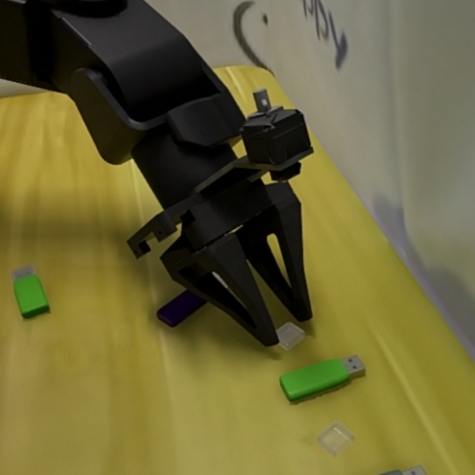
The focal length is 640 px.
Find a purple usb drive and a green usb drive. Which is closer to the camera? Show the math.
Purple usb drive: pixel (179, 306), depth ~ 43.2 cm
Green usb drive: pixel (310, 376), depth ~ 37.7 cm
Compare the depths: 37.7 < 43.2
Answer: green usb drive
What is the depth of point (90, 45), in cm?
37.0
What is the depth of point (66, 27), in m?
0.378
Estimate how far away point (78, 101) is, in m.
0.391
